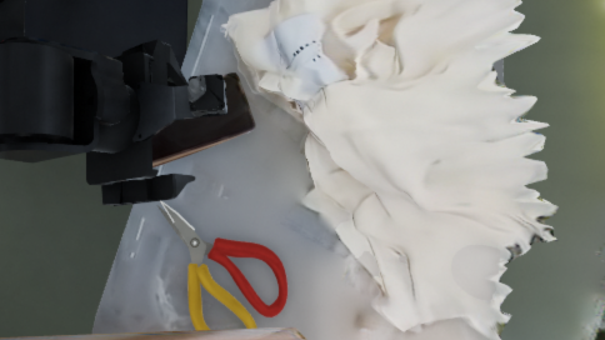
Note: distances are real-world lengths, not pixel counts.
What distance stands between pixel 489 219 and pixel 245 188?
0.269 meters

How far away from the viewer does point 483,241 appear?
549 mm

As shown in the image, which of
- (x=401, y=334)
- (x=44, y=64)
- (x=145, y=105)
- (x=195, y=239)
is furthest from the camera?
(x=401, y=334)

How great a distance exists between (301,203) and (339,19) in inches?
7.91

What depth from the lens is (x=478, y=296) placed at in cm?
54.6

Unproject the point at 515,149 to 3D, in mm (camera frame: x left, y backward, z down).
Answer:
(-232, -533, -27)

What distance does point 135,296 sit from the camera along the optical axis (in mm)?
457

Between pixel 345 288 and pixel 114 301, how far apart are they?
239 millimetres

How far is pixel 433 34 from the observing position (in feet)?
1.447

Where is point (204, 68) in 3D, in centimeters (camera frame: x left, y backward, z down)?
(11.4, -49.6, -11.8)

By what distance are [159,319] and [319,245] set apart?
181mm

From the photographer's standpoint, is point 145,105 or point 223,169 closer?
point 145,105

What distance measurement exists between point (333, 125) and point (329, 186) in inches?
4.55

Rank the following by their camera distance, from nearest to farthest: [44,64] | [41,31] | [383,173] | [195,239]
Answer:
1. [44,64]
2. [383,173]
3. [195,239]
4. [41,31]

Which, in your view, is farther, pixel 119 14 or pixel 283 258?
pixel 119 14

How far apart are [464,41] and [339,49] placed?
14.1 centimetres

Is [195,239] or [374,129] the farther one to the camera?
[195,239]

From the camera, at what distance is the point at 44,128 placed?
0.251m

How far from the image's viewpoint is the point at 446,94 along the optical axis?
42.9 centimetres

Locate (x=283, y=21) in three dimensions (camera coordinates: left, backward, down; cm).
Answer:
(1.9, -41.4, -14.2)

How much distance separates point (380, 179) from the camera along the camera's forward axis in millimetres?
439

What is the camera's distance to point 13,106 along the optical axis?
24.2cm

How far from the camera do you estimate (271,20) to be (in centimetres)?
43.2
